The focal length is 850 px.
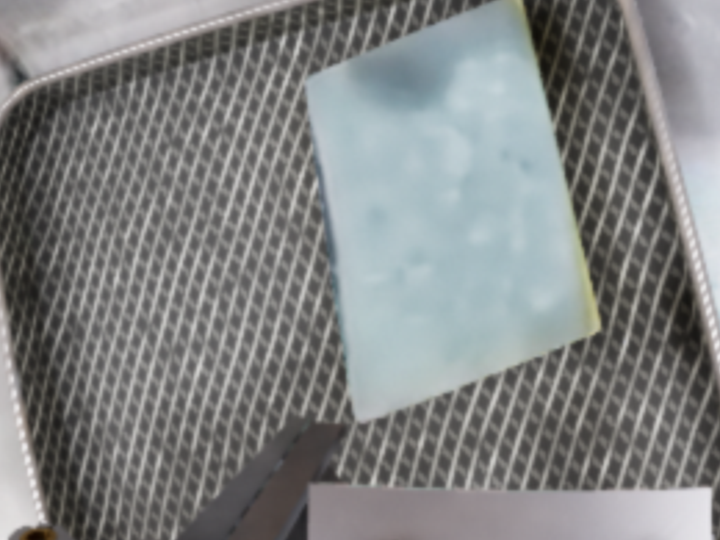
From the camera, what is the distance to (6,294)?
311mm

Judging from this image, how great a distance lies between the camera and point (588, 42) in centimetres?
27.9

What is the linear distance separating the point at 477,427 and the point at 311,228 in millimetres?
90

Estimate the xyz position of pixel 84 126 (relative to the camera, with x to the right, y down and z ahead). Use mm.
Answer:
(-112, -54, 329)

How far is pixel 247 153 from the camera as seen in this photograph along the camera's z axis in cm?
31.0

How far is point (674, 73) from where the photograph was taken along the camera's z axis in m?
0.274

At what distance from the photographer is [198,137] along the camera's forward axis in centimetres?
31.5

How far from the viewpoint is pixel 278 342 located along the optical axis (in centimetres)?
30.4

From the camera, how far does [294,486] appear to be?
0.153 metres

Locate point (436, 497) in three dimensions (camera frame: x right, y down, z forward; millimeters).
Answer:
(5, 15, 56)

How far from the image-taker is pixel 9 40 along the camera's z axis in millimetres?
334

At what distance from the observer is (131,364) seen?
0.320 m

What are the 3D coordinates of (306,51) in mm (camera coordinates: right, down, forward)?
(-21, -79, 305)
